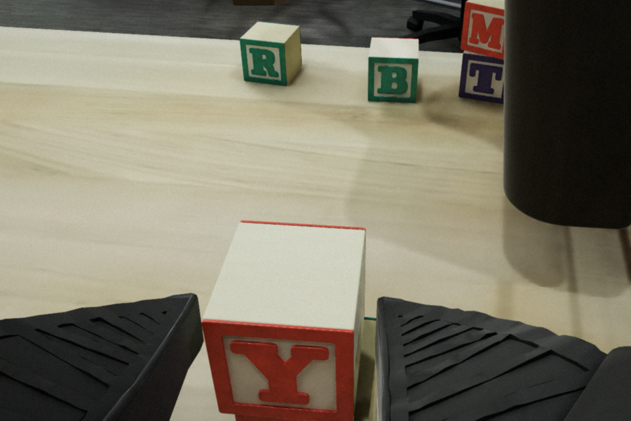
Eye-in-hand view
Work out how far left or right the letter block at pixel (394, 77) is from the claw.
a) left 3.6 cm
b) right 3.6 cm
b
How far must the arm move sideways so the gripper is aligned with the spot at (369, 155)?
a) left 2.1 cm
b) right 2.1 cm
b
The spot at (135, 213), left of the hand or right of it?
a) right
b) left
b
